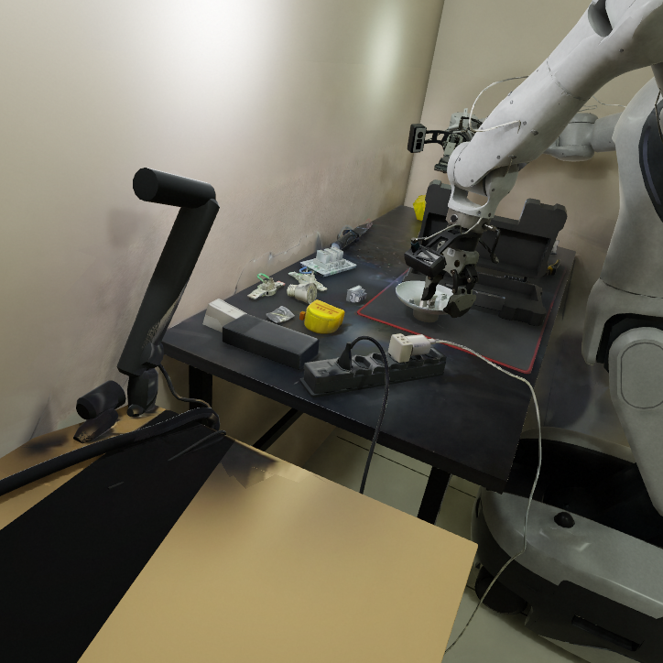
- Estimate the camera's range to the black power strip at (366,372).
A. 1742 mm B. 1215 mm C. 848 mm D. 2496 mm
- C
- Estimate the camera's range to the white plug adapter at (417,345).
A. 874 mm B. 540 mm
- A
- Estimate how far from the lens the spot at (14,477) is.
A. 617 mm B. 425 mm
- A
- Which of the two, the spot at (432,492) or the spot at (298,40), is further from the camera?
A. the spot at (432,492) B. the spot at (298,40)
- B
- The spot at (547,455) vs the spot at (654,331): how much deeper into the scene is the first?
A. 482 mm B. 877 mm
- A
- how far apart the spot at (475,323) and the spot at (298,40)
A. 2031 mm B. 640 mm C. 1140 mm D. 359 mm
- B
